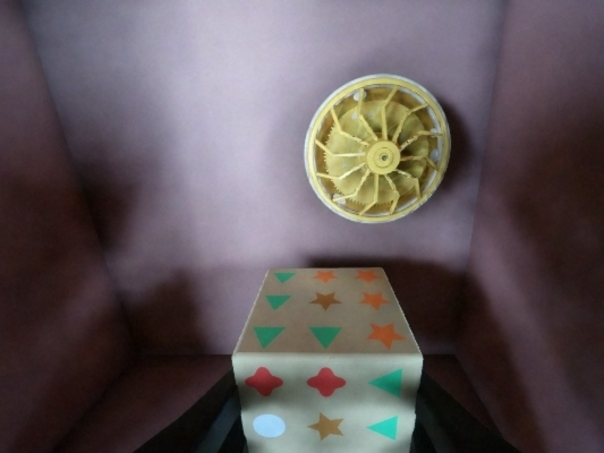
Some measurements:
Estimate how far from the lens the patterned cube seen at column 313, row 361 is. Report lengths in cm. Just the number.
6.8
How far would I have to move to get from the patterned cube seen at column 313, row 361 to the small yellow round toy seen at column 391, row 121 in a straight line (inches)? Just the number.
3.1
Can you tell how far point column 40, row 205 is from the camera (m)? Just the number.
0.114
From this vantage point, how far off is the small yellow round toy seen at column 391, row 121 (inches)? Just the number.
3.5
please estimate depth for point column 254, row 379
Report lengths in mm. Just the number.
71
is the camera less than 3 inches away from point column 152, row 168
No.
